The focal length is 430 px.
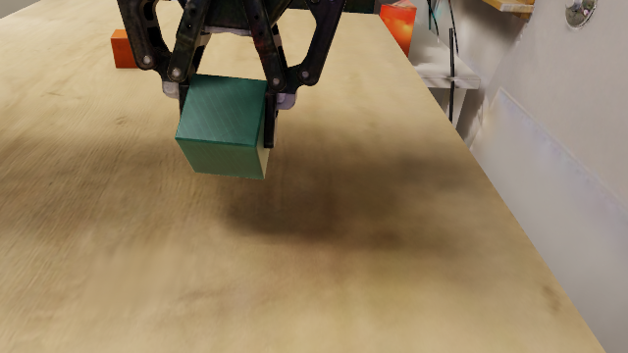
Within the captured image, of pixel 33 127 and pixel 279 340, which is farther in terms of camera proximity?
pixel 33 127

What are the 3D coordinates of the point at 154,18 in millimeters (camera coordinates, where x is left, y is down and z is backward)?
(103, -103, -281)

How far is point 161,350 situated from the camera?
232mm

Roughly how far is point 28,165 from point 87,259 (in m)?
0.140

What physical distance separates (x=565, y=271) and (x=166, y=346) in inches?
31.70

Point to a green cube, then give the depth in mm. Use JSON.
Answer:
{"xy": [211, 146], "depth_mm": 267}

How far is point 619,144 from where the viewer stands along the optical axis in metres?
0.692

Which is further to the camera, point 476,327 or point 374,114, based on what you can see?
point 374,114

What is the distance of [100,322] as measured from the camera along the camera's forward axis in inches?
9.59

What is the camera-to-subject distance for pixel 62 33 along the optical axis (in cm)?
65.5

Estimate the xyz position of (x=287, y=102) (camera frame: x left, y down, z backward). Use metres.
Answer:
(0.017, -0.048, -0.279)

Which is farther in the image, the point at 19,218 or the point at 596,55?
the point at 596,55

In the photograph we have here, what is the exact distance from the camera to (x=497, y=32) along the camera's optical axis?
106.4 centimetres

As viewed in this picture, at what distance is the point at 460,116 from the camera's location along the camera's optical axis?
1.266 m

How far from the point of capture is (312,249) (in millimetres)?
305

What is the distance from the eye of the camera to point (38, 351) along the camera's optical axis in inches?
8.91

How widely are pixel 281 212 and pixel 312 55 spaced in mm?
128

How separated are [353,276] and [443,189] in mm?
138
